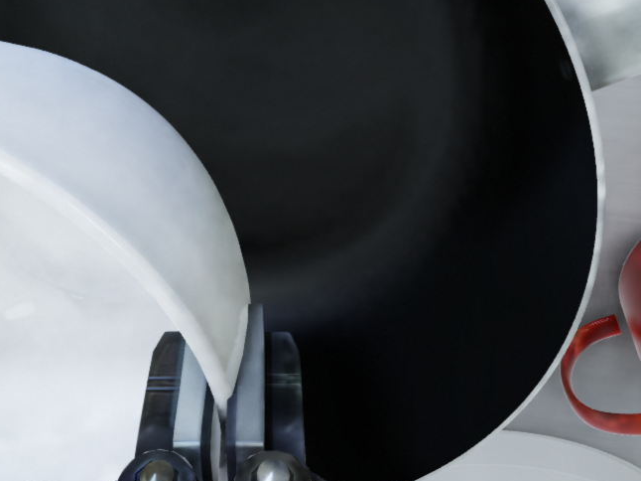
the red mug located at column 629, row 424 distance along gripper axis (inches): 1.7
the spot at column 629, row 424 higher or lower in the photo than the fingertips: lower
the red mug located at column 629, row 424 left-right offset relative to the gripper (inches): 5.4 to the right
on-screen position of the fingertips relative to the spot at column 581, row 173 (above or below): below
